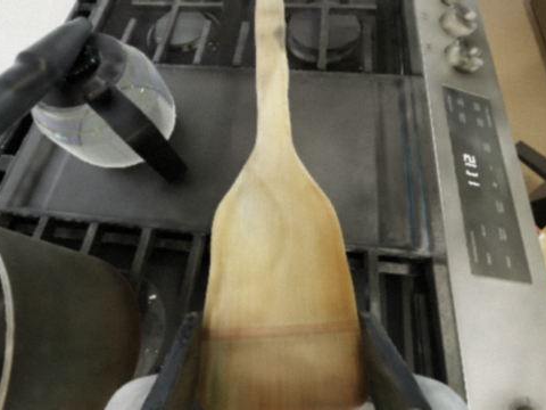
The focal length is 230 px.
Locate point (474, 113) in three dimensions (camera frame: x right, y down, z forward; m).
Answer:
(0.272, -0.124, 0.326)

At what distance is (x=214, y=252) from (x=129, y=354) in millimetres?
149

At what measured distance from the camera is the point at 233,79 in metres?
0.32

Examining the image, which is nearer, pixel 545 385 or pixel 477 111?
pixel 545 385

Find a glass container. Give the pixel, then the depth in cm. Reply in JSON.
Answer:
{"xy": [96, 120], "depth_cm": 20.3}

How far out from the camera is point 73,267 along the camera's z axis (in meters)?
0.16

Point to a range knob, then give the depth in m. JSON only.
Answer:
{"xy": [458, 49], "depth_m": 0.334}

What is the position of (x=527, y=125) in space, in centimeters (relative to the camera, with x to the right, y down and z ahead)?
(141.7, -44.3, 135.8)

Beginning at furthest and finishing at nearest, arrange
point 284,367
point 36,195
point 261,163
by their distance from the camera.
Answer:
1. point 36,195
2. point 261,163
3. point 284,367

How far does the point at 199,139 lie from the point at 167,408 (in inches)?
10.64

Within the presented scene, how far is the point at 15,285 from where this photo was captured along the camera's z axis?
10.8 cm

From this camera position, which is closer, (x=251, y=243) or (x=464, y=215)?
(x=251, y=243)

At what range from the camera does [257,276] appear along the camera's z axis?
9.8cm

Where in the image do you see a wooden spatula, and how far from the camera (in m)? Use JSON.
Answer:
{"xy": [263, 330], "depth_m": 0.089}

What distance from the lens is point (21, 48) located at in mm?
392

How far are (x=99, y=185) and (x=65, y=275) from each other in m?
0.16

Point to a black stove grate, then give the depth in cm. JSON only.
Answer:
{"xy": [160, 49], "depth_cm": 33.4}

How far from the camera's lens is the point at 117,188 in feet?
0.88

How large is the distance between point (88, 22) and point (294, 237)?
0.28 meters

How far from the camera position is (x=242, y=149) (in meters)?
0.28

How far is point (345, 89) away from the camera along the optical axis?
30.7 cm
